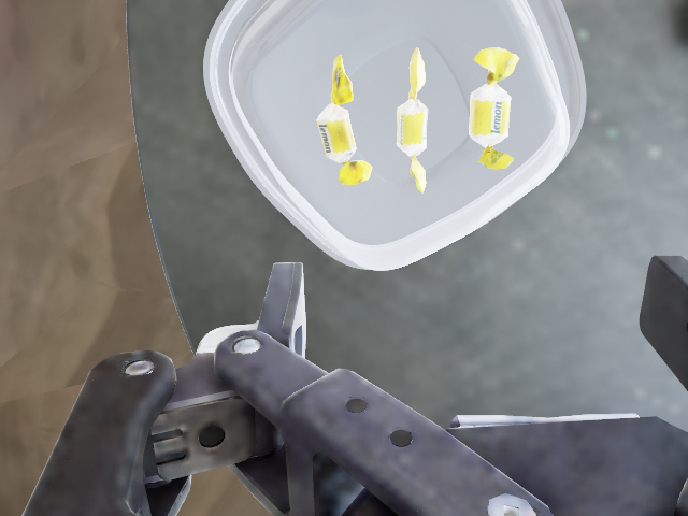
Prompt: Of the two, the point at (106,90) and the sweet seen at (414,140), which is closest to the camera?
Response: the sweet seen at (414,140)

Prompt: From where the camera is, is the point at (28,95) the more distant one compared to the point at (360,369)? (Y/N)
Response: Y

Prompt: Order the point at (224,284) and the point at (34,396) by distance to the camera: which is closest?
Response: the point at (224,284)

Prompt: Which is the more distant of the point at (104,241) and the point at (412,333)?
Response: the point at (104,241)

